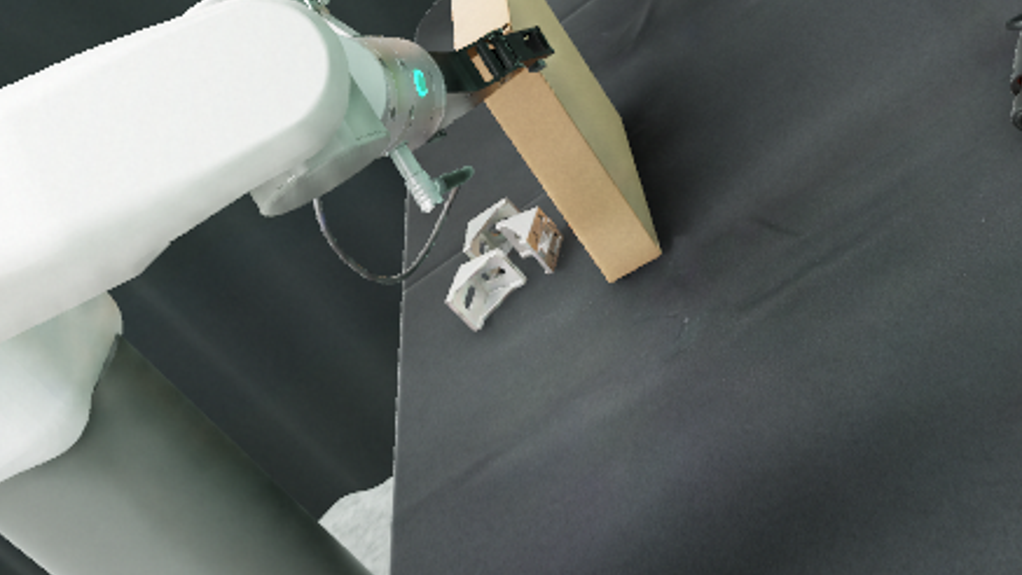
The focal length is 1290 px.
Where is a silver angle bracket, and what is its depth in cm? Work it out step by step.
Pixel: (499, 291)
Edges: (456, 312), (507, 258)
Apparent size = sqrt((507 - 456)^2 + (312 - 258)^2) = 74 px
Actual size: about 5.5 cm
Distance = focal length * actual size / apparent size = 1290 * 5.5 / 74 = 95.9 cm
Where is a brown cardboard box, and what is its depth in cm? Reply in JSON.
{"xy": [553, 118], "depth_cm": 81.3}
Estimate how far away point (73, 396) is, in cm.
94.3
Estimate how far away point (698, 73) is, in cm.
102.6
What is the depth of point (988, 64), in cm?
79.8
